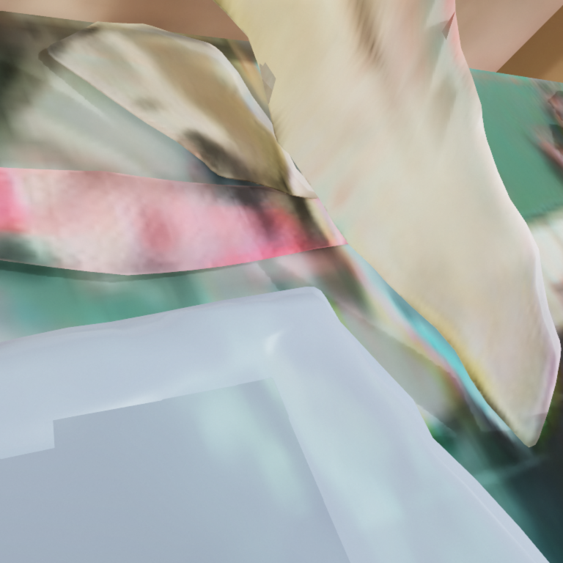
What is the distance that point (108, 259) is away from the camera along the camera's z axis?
0.491 feet

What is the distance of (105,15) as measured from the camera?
0.657ft

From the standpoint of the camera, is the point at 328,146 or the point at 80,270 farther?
the point at 328,146

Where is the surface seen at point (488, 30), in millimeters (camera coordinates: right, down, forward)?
(97, -118, 324)

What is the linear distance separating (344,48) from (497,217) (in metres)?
0.055

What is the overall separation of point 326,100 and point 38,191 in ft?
0.234

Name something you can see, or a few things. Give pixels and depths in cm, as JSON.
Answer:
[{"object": "loose pink ribbon", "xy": [152, 231], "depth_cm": 16.0}, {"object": "crumpled beige scrap", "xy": [205, 122], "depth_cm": 19.5}]

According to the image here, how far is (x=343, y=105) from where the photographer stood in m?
0.168

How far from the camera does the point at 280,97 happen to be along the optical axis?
0.566 feet

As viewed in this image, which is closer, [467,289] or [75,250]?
[75,250]

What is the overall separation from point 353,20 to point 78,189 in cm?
7.4

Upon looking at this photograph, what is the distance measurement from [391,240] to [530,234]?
0.116 ft

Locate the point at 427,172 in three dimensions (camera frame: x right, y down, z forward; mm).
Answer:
(35, -26, 166)

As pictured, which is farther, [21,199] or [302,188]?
[302,188]

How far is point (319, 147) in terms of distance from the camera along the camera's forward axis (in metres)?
0.173

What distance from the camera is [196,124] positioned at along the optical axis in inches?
7.53

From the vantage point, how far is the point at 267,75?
0.558 ft

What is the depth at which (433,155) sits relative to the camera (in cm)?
16.5
